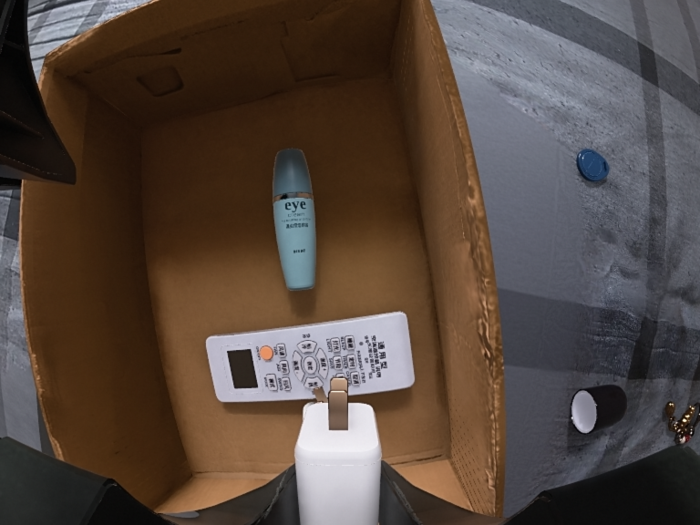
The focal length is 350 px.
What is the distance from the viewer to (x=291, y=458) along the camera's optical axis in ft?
0.732

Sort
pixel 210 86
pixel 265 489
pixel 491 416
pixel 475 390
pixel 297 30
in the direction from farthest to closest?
pixel 210 86, pixel 297 30, pixel 475 390, pixel 491 416, pixel 265 489

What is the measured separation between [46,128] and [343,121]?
0.191 m

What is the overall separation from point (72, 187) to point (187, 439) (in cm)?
19.5

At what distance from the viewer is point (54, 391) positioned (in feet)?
0.421

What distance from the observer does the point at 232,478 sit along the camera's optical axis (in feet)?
0.730

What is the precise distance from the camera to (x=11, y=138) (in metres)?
0.105

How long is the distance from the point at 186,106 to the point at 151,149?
0.044m

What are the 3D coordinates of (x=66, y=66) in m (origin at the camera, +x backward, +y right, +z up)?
(-0.140, -0.173, 0.120)

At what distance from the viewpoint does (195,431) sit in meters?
0.224

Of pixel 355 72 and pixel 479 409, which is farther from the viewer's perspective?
pixel 355 72

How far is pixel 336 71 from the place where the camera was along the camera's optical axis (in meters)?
0.219

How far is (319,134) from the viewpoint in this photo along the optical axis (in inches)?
9.12

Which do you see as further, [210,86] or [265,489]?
[210,86]

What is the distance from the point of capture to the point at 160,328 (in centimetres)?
22.7

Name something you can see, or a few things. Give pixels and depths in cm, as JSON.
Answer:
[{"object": "blue key fob tag", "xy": [595, 169], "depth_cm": 23.3}, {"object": "light blue cosmetic bottle", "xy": [299, 246], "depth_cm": 20.4}, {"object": "black round cap", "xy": [590, 405], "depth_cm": 22.3}, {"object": "white air conditioner remote", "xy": [261, 378], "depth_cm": 21.1}, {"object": "white charger block", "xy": [343, 491], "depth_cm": 8.9}]

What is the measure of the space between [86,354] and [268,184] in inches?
6.34

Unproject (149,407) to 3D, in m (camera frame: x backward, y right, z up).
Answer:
(-0.200, -0.139, -0.101)
